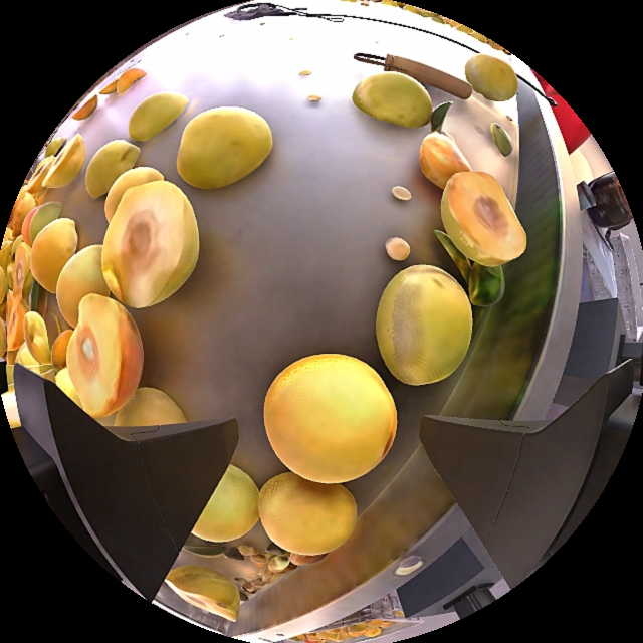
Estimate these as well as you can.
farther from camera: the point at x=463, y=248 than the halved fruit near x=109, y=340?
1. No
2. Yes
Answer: 2
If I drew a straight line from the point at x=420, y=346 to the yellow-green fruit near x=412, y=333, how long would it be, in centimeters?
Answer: 0.6 centimeters
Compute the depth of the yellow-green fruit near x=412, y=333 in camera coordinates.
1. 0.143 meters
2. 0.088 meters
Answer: 2
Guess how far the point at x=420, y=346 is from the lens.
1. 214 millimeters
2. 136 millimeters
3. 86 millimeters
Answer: 3
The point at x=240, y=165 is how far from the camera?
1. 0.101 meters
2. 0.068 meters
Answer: 1
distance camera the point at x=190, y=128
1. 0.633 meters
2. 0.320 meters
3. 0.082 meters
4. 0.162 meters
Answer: 3
